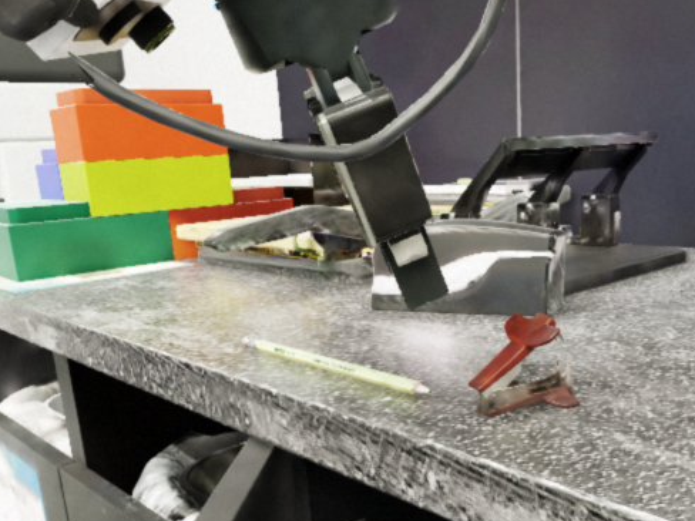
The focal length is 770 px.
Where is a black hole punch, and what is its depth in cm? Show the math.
Pixel: (571, 153)
Edge pixels: (538, 136), (581, 291)
Span in pixels = √((581 − 538)² + (291 − 136)²) = 161 px
True span ≈ 13.8 cm
Distance from the camera = focal length × true span ÷ span in pixels = 770 × 13.8 ÷ 161 = 66.0 cm
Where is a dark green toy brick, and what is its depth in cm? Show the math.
Pixel: (71, 245)
Edge pixels: (75, 201), (83, 273)
Span in pixels = √((83 − 75)² + (273 − 201)²) = 72 px
True span ≈ 8.6 cm
Distance from the camera = focal length × true span ÷ span in pixels = 770 × 8.6 ÷ 72 = 92.0 cm
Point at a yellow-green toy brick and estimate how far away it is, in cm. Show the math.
Pixel: (90, 184)
Edge pixels: (62, 190), (230, 182)
Span in pixels = √((230 − 62)² + (190 − 182)²) = 168 px
True span ≈ 20.7 cm
Distance from the camera = focal length × true span ÷ span in pixels = 770 × 20.7 ÷ 168 = 94.9 cm
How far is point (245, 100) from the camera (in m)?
1.487
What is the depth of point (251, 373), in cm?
47.4
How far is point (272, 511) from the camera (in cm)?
44.9
